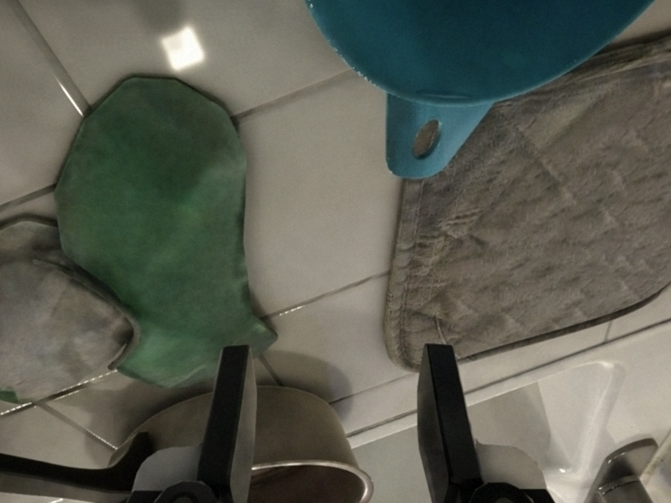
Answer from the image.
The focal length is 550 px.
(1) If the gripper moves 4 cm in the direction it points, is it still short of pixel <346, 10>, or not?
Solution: Yes.
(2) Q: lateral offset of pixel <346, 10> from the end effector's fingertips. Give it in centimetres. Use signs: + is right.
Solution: 0.2
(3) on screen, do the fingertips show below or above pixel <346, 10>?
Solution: Below.
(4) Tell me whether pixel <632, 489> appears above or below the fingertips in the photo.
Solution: Below.
